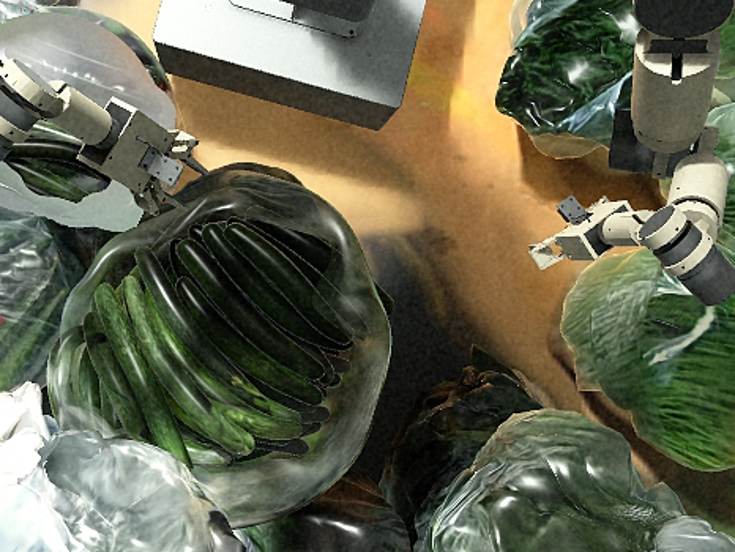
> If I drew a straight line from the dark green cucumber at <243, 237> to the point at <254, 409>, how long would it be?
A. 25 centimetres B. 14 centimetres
A
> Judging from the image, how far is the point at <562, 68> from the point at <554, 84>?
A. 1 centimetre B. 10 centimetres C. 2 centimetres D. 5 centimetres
D
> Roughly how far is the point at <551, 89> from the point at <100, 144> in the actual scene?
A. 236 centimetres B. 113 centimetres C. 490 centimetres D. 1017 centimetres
B
